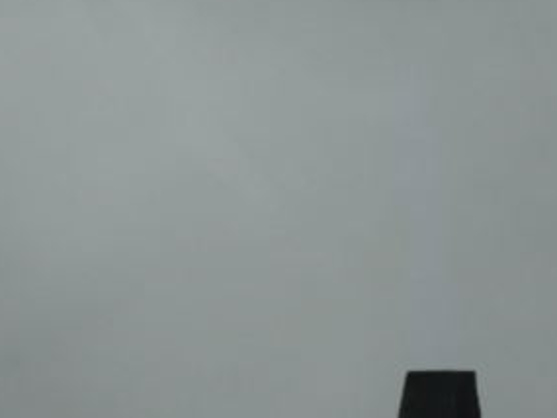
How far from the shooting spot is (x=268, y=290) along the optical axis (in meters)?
0.257

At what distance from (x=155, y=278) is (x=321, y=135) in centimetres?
3.4

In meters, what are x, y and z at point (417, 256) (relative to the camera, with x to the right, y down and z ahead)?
(0.022, 0.007, 0.256)

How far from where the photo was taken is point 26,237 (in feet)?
0.854

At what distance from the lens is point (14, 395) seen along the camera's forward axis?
0.257 meters

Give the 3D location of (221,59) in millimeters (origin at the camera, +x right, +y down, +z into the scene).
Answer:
(-9, -23, 262)

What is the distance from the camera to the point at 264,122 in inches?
10.26

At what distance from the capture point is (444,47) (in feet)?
0.854

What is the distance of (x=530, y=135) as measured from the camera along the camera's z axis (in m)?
0.258

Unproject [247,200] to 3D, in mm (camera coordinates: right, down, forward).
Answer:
(-5, -1, 259)

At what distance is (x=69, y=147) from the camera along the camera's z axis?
26.2cm

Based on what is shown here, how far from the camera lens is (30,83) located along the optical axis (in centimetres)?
26.4

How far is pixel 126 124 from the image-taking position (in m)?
0.262
